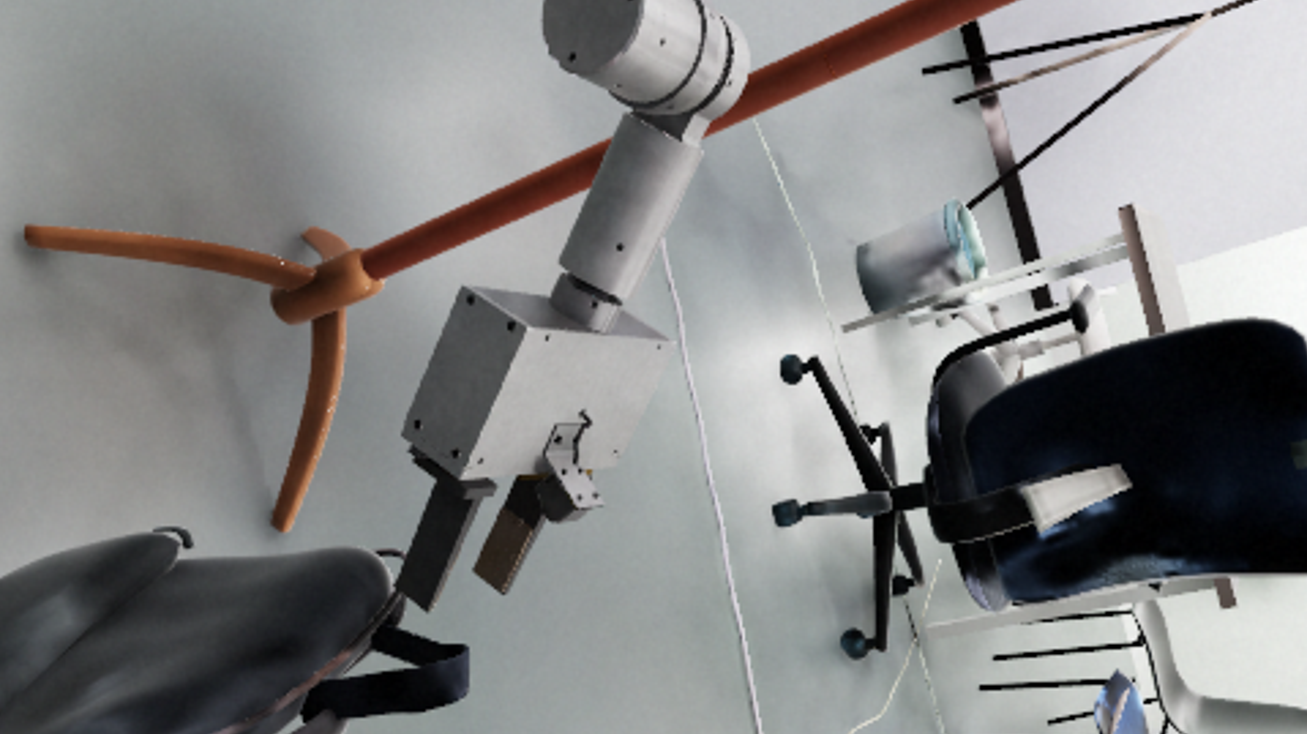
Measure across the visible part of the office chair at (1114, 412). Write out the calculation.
Real size ≈ 60.8 cm
Opposite edges: (1092, 287), (1145, 583)
Size in the image = √((1145 − 1092)² + (583 − 287)²) = 301 px
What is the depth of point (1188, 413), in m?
2.116
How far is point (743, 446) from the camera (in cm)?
242.9
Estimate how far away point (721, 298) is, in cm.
249.3
